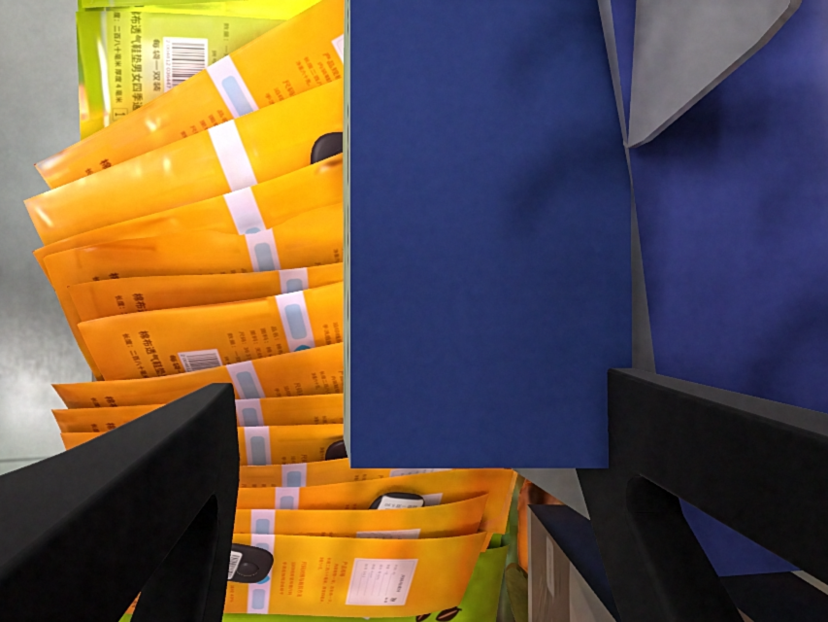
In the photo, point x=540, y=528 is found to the right of the gripper.
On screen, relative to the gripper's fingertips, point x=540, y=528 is lower.
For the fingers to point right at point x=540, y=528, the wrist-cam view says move down.
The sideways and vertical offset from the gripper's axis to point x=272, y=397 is 5.1 centimetres left and 17.8 centimetres down.
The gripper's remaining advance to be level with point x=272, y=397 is 28.8 centimetres.
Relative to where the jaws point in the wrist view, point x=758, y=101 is 3.8 centimetres up.
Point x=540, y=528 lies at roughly 24.9 centimetres from the camera.
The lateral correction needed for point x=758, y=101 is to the right.
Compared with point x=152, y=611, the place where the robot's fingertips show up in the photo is higher.
